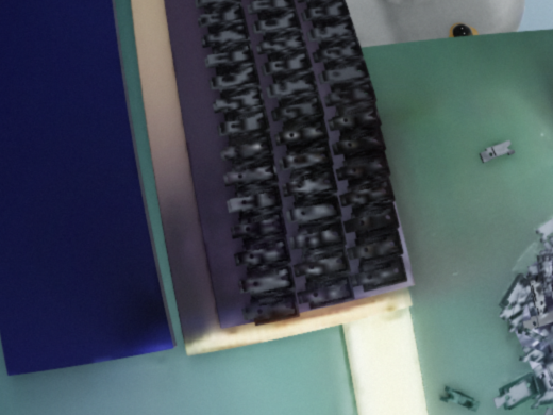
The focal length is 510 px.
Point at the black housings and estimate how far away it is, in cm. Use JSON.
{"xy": [328, 20], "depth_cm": 39.6}
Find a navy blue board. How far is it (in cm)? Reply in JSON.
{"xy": [35, 64], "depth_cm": 39.4}
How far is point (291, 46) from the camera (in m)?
0.390
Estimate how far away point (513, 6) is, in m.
0.948
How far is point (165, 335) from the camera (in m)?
0.338
